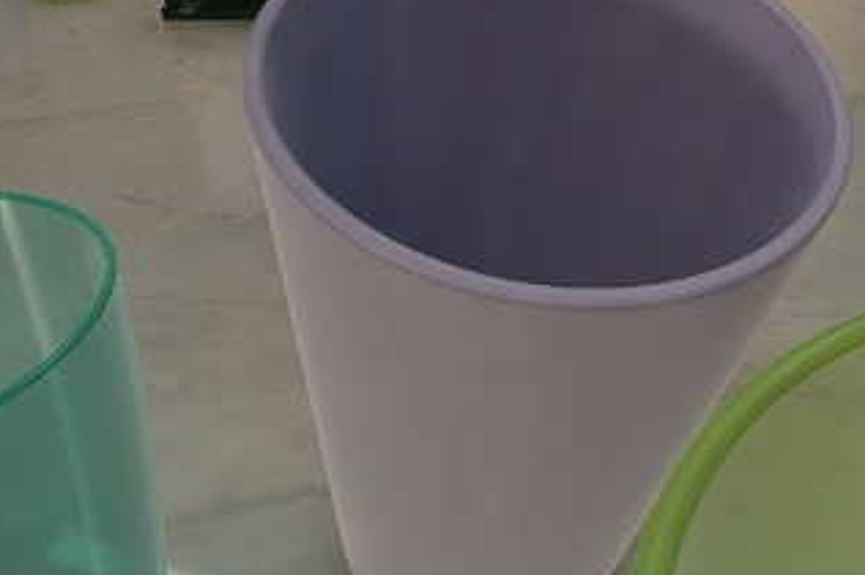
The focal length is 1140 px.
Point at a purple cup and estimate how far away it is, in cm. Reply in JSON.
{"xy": [488, 371], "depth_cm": 14.5}
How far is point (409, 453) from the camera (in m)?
0.169
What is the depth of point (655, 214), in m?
0.221
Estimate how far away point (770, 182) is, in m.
0.189
